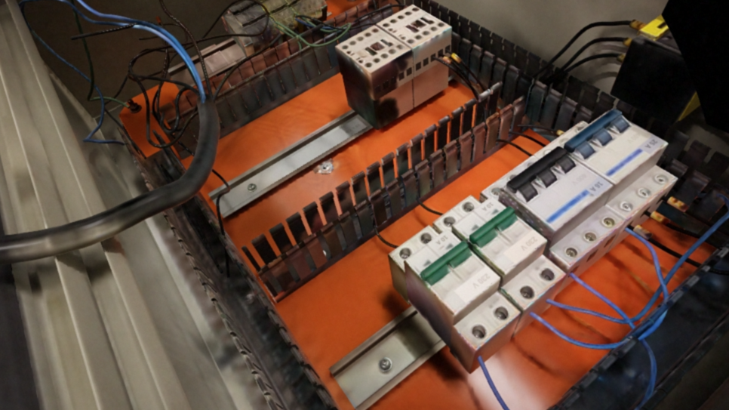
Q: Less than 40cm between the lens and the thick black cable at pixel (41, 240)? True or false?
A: true
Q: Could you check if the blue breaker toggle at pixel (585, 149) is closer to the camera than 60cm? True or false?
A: true
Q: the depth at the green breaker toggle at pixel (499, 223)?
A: approx. 27cm
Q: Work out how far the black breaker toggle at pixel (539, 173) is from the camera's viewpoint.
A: approx. 28cm
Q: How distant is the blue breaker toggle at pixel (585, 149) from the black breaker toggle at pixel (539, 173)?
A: approx. 4cm
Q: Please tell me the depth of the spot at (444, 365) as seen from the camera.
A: approx. 29cm
